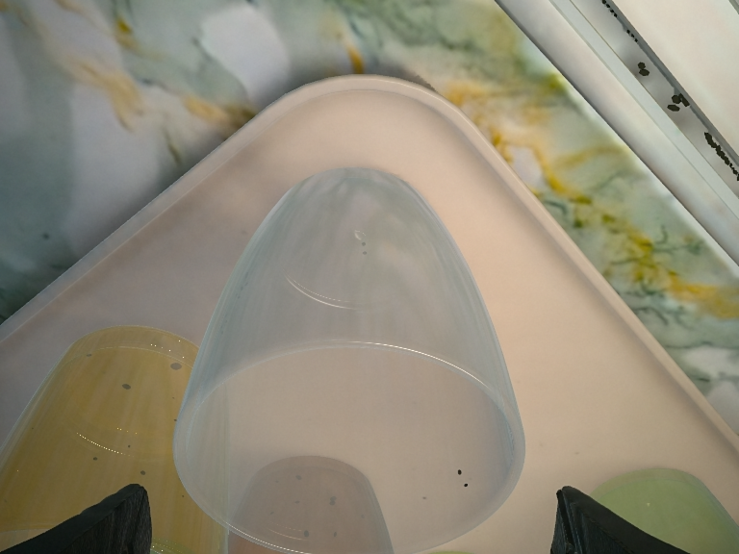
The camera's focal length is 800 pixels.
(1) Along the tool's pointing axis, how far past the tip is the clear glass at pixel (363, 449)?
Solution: Approximately 4.2 centimeters
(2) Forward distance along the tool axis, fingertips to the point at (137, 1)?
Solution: Approximately 6.0 centimeters
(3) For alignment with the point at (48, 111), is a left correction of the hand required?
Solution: Yes
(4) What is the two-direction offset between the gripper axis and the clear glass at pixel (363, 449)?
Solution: Right 0.2 centimeters, down 1.2 centimeters
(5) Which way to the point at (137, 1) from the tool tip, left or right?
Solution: Left
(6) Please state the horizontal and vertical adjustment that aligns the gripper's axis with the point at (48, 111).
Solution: Left 7.9 centimeters, up 7.3 centimeters
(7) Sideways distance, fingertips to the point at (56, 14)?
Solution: Left 7.1 centimeters
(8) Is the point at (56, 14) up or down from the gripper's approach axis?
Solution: Up
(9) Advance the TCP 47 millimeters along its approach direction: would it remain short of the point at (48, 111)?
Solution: Yes
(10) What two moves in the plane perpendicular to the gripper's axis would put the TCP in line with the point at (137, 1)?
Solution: Left 5.1 centimeters, up 10.0 centimeters
